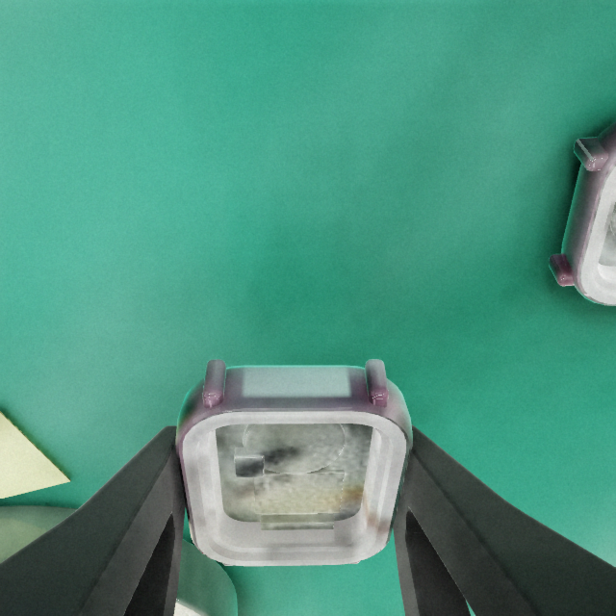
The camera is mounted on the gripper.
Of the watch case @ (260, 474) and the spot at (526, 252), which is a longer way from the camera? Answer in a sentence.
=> Looking at the watch case @ (260, 474) and the spot at (526, 252), the one further back is the spot at (526, 252).
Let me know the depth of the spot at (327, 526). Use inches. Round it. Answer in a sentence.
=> The spot at (327, 526) has a depth from the camera of 5 inches.
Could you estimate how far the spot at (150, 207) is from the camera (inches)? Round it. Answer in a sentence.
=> The camera is separated from the spot at (150, 207) by 5 inches.
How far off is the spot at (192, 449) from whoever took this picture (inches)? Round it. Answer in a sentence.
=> From the lens, the spot at (192, 449) is about 4 inches away.
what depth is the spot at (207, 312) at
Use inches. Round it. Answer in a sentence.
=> In this image, the depth of the spot at (207, 312) is roughly 5 inches.
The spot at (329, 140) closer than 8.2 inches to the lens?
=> Yes.
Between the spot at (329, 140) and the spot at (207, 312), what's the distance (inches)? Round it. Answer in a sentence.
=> The actual distance between the spot at (329, 140) and the spot at (207, 312) is close to 2 inches.
